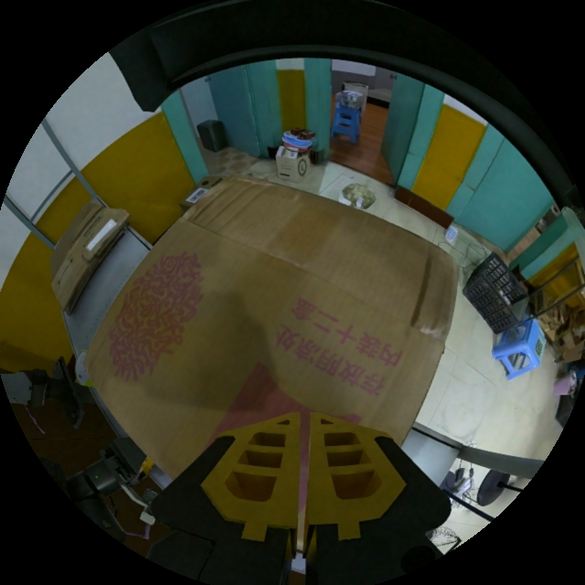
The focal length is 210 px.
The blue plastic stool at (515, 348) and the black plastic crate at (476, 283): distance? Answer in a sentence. The direct distance between the blue plastic stool at (515, 348) and the black plastic crate at (476, 283) works out to 538 millimeters.
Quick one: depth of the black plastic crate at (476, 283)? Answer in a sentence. The range from the camera to the black plastic crate at (476, 283) is 1018 millimeters.
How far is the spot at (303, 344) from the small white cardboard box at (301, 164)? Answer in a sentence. A straight line from the spot at (303, 344) to the small white cardboard box at (301, 164) would be 1843 millimeters long.
